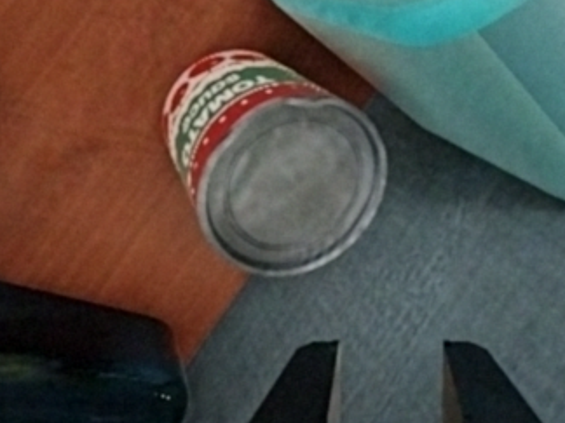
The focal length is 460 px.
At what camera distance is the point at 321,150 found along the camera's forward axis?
154 millimetres

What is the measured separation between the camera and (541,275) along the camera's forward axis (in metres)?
0.151

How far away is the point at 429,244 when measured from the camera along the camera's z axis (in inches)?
7.69

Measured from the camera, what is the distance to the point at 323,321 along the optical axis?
0.231 metres

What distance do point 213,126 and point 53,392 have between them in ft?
0.402

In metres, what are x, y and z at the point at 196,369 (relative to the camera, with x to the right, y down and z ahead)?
(-0.045, 0.089, 0.304)

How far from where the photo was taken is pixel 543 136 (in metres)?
0.110

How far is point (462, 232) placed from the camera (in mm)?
183

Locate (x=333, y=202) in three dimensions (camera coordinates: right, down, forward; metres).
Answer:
(0.020, -0.004, 0.165)

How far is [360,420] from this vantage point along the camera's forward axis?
19.3cm

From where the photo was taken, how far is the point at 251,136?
14.3 cm

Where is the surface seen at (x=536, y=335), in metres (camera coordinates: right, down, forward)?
(0.084, 0.041, 0.146)

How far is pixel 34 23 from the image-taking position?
18.2 centimetres
